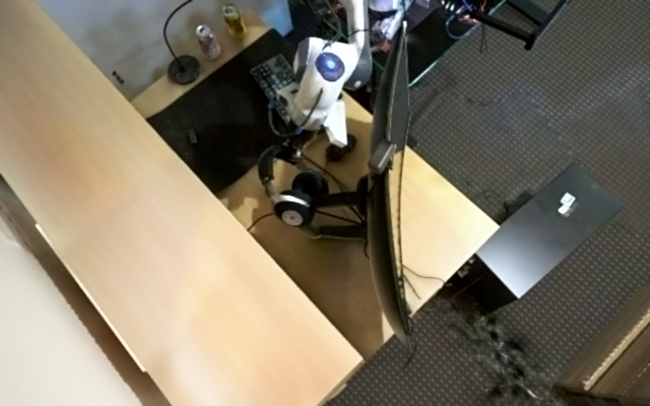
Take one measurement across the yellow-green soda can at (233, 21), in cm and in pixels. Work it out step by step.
True size ~ 12.2 cm
Edges: (227, 4), (240, 37)
Size in pixels = sqrt((240 - 227)**2 + (37 - 4)**2) = 35 px
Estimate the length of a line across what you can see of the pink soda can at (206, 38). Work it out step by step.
True size ~ 12.3 cm
Edges: (202, 24), (213, 58)
Size in pixels = sqrt((213 - 202)**2 + (58 - 24)**2) = 36 px
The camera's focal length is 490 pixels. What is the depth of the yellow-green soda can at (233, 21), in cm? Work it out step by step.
Distance from the camera = focal length * true size / size in pixels = 490 * 12.2 / 35 = 170.8 cm
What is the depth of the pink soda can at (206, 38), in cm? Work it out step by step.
Distance from the camera = focal length * true size / size in pixels = 490 * 12.3 / 36 = 167.4 cm
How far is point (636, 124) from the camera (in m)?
2.394
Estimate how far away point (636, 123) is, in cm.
239.6
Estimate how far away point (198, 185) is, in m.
0.822
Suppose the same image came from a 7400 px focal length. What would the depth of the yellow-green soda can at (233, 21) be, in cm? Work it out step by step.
Distance from the camera = focal length * true size / size in pixels = 7400 * 12.2 / 35 = 2579.4 cm
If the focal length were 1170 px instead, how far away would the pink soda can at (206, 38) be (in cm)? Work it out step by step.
Distance from the camera = focal length * true size / size in pixels = 1170 * 12.3 / 36 = 399.8 cm
